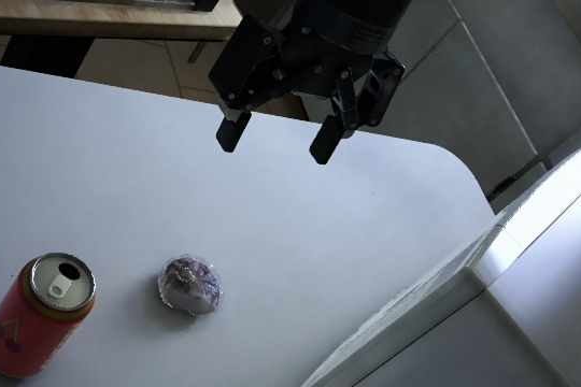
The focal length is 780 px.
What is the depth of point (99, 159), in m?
0.91
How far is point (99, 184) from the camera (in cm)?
88.9
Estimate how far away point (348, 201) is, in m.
1.13
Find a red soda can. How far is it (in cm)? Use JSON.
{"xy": [62, 288], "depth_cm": 63.8}
